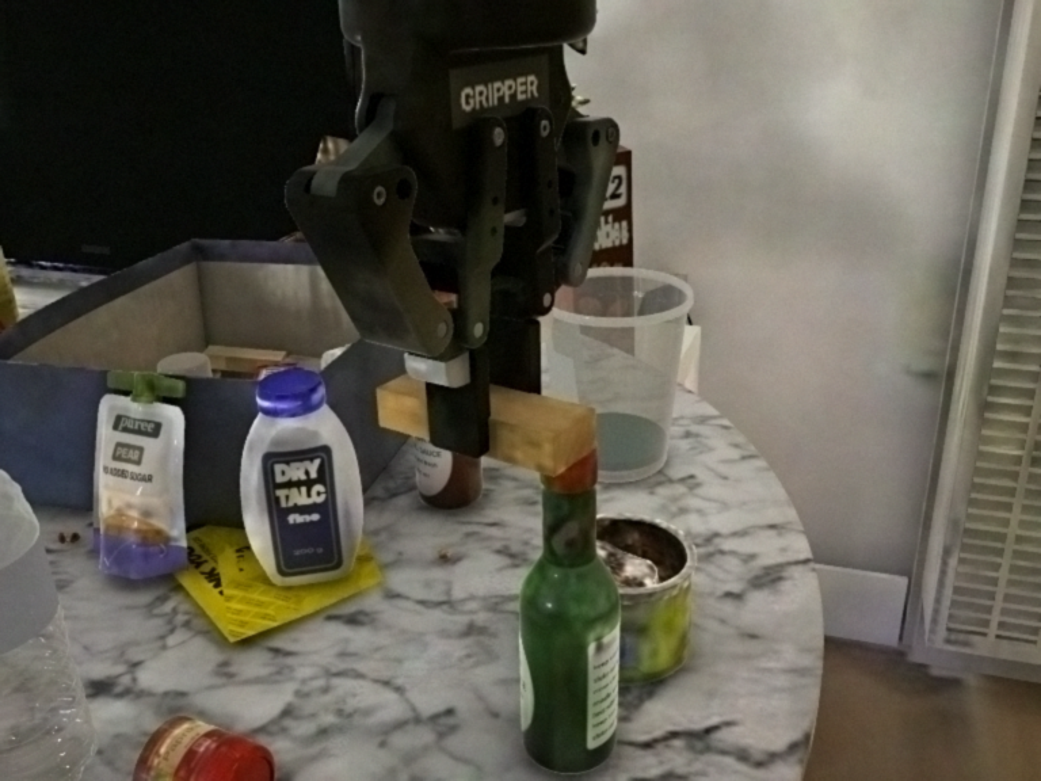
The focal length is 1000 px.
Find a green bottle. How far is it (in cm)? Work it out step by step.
Pixel: (559, 719)
Opposite edges: (519, 629), (619, 629)
Size in the image = 619 - 519 = 100 px
Physical size ≈ 4.7 cm
Depth = focal length · physical size / size in the image = 1000 · 4.7 / 100 = 47.0 cm
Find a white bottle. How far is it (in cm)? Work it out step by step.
Pixel: (323, 511)
Opposite edges: (241, 503), (361, 488)
Size in the image = √((361 - 241)² + (503 - 488)²) = 121 px
Physical size ≈ 7.3 cm
Depth = focal length · physical size / size in the image = 1000 · 7.3 / 121 = 60.3 cm
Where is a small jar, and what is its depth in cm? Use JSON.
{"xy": [166, 761], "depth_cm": 45.7}
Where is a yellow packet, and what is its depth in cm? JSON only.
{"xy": [248, 587], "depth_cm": 63.9}
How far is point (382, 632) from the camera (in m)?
0.602
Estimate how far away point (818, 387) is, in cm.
157.1
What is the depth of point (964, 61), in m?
1.325
